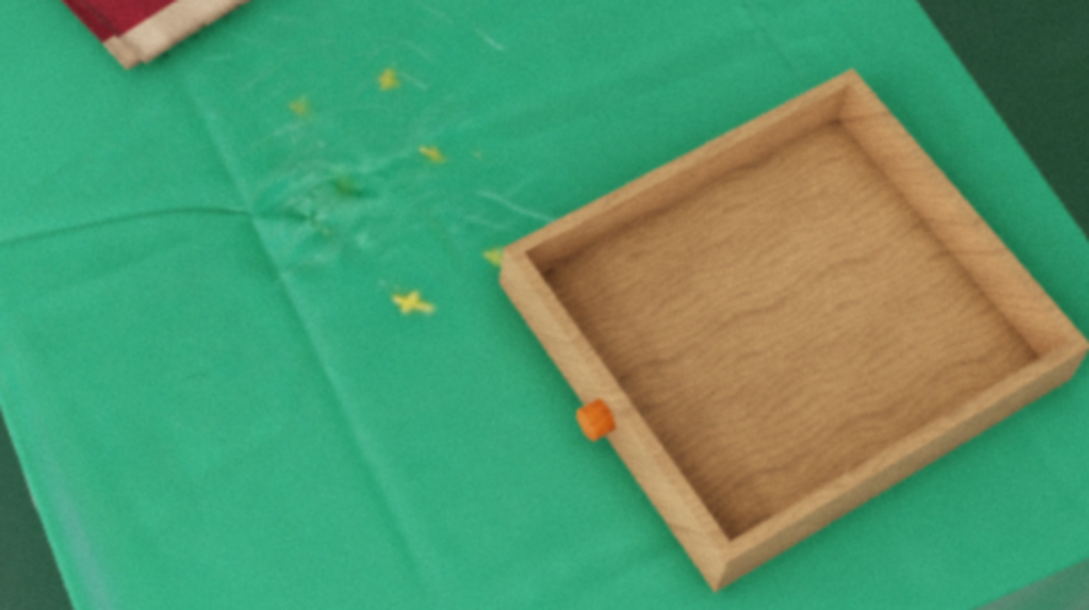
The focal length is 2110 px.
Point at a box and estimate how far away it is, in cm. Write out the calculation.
Position in the image: (878, 285)
Endpoints: (694, 150), (894, 484)
Apparent size = √((894 - 694)² + (484 - 150)²) = 389 px
Physical size ≈ 20.8 cm
Depth = focal length · physical size / apparent size = 2110 · 20.8 / 389 = 112.8 cm
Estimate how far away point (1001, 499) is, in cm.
108.8
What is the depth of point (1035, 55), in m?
2.11
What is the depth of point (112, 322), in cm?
113.1
